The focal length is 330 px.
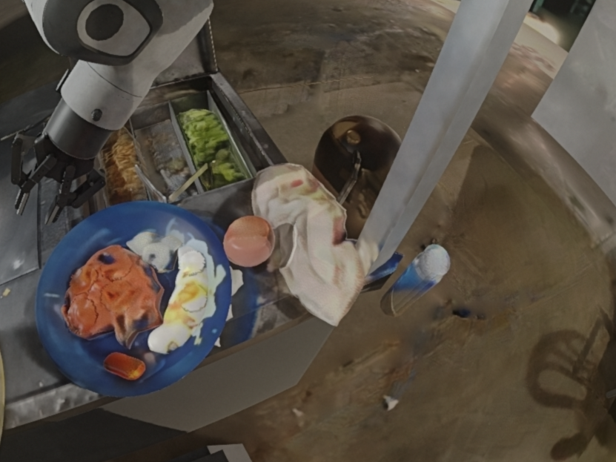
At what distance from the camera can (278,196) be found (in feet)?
1.43

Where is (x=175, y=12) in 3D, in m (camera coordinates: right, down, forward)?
(-0.121, -0.201, 0.246)

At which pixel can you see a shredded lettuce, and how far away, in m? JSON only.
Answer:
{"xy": [215, 173], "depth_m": 0.529}

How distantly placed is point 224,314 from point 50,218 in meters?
0.27

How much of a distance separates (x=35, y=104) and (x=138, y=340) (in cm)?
63.3

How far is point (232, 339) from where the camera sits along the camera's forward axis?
0.34m

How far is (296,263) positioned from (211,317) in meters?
0.11

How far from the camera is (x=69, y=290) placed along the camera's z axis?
0.31m

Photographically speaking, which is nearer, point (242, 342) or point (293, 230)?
point (242, 342)

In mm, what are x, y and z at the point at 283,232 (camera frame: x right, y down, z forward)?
(-31, 2, 418)

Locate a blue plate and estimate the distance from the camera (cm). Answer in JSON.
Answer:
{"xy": [49, 319], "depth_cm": 27.9}

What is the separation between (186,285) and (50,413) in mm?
220

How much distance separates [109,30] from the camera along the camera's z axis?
7.77 inches

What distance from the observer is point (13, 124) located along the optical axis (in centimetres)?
49.2

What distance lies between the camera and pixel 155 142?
0.60 m

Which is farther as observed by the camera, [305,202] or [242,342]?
[305,202]

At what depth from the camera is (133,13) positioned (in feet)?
0.66

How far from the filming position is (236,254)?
0.35 meters

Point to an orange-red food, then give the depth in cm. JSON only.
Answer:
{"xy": [83, 308], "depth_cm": 30.0}

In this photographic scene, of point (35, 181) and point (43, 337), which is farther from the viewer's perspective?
point (35, 181)
